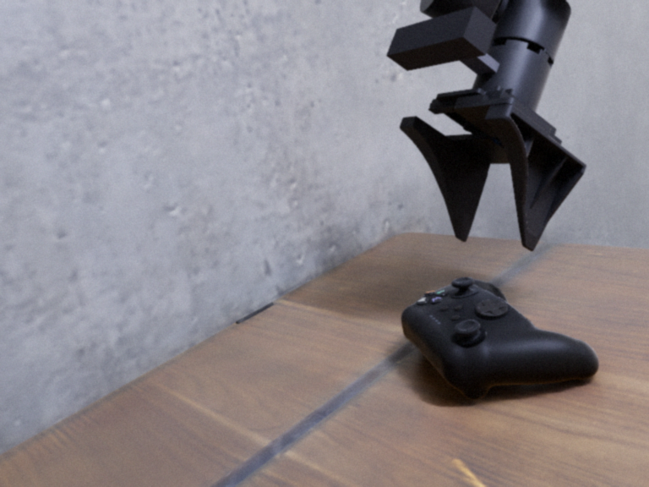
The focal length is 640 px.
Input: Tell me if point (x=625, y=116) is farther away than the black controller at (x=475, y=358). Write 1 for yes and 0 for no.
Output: 1
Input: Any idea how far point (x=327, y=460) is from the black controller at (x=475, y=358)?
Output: approximately 4.7 in
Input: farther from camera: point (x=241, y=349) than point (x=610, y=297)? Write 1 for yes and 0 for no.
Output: 1
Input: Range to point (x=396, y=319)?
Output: approximately 23.6 in
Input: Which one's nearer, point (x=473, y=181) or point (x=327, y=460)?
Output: point (x=327, y=460)
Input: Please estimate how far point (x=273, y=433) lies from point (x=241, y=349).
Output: approximately 6.4 in
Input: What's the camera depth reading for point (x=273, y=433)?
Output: approximately 18.5 in
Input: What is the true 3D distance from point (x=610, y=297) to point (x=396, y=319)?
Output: approximately 7.3 in
